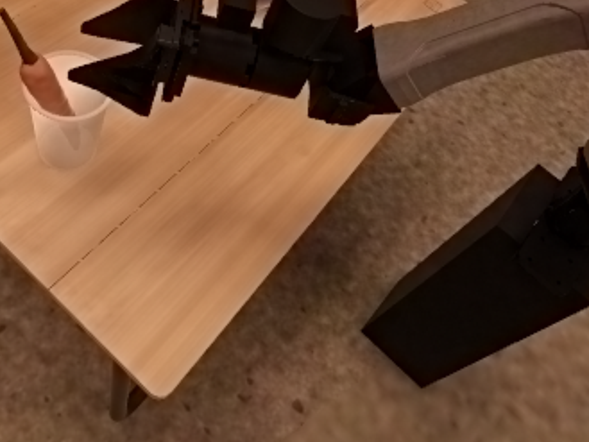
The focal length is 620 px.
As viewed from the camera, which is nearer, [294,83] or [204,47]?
[204,47]

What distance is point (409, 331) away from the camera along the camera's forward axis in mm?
1114

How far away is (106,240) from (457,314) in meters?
0.570

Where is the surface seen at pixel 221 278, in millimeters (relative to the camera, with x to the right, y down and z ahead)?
(-81, 58, 679)

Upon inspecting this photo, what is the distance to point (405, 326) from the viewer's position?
3.642ft

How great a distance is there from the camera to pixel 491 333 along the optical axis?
980mm

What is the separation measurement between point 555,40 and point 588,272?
16.71 inches

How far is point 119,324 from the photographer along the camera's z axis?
62.4cm

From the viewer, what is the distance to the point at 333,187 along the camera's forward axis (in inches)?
30.57

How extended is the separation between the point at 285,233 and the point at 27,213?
0.285m

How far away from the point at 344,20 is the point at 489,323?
61.4cm

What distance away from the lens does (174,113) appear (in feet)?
2.464

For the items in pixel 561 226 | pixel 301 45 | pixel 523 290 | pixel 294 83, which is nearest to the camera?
pixel 301 45

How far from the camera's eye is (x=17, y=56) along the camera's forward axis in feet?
2.347

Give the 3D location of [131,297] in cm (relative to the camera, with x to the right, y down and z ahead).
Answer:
(-16.7, 7.5, 63.9)

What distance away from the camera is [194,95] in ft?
2.533
